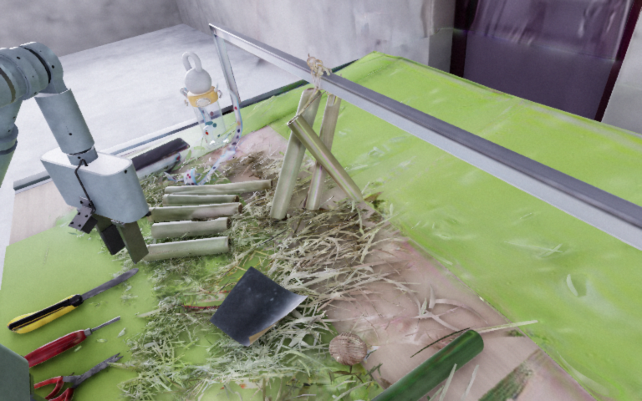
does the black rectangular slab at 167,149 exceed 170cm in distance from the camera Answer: No.
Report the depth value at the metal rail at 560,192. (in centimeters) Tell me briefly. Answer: 38.9cm or so.
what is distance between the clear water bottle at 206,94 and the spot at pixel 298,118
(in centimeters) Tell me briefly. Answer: Roughly 42.2cm.
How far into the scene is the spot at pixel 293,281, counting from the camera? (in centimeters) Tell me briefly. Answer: Its depth is about 68.4cm.
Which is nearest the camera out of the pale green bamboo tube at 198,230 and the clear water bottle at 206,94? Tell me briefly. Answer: The pale green bamboo tube is nearer the lens.
